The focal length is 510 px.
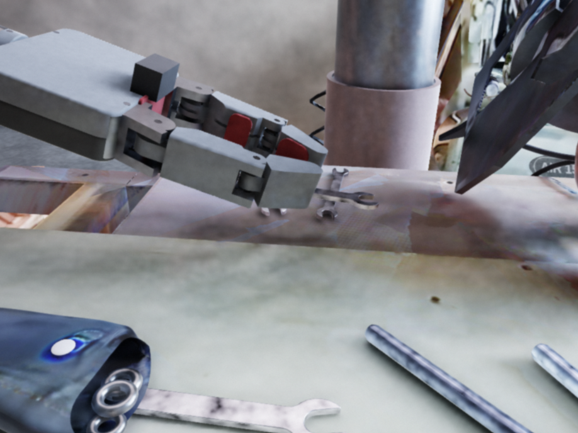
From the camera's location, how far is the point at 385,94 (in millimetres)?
637

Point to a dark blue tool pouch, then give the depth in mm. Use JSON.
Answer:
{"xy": [98, 392], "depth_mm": 263}

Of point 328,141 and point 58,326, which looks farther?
point 328,141

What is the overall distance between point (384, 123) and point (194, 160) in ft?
1.139

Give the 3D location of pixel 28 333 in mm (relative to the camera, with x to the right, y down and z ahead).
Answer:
(-146, 66, 289)

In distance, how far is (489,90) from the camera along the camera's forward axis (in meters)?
2.053

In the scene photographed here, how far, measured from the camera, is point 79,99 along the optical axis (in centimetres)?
36.2

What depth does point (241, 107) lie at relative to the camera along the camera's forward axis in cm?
46.4

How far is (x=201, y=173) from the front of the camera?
1.249ft

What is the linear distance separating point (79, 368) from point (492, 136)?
36.2cm

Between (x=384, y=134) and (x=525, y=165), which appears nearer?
(x=384, y=134)

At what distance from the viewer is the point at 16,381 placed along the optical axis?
0.843 feet

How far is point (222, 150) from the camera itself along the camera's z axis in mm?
376

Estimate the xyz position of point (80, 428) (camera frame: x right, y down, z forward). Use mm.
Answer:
(-105, 107, 259)

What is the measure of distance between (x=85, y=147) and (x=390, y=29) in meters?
0.400

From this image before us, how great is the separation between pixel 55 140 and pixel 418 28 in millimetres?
441

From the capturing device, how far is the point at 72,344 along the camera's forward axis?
274 mm

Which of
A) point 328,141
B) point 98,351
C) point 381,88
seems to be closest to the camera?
point 98,351
